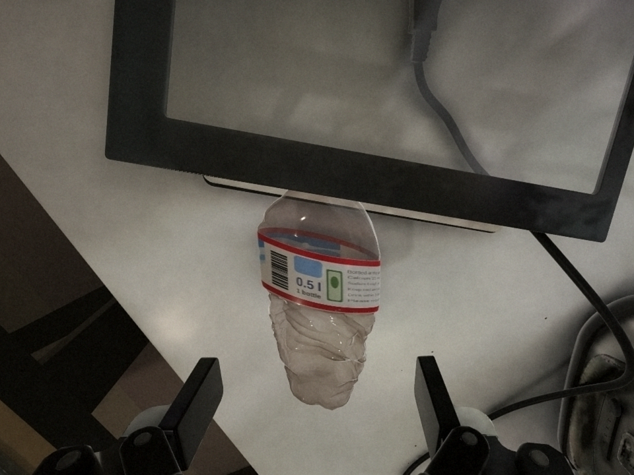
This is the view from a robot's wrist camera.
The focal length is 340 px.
* **camera-to-spot at pixel x=570, y=198 distance (centimetres):** 17.9
* **camera-to-crushed water bottle at pixel x=321, y=343 distance (centimetres):** 22.9
* **camera-to-black power cord at pixel x=591, y=293 distance (centimetres):** 18.4
